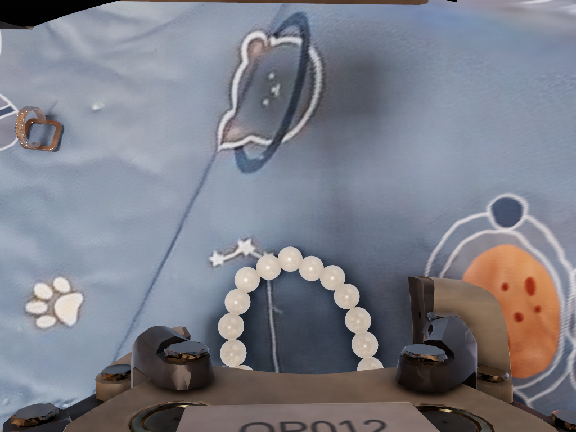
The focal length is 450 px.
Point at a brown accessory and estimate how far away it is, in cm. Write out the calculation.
Pixel: (23, 142)
Edges: (15, 125), (61, 131)
Size in the image = sqrt((61 - 15)^2 + (131 - 125)^2) = 46 px
Real size ≈ 1.9 cm
Depth = focal length * real size / size in the image = 450 * 1.9 / 46 = 18.6 cm
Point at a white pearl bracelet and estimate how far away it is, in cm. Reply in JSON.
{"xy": [270, 270], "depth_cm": 17.3}
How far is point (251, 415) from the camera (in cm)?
6.6
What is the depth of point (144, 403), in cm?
7.1
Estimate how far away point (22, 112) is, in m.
0.183
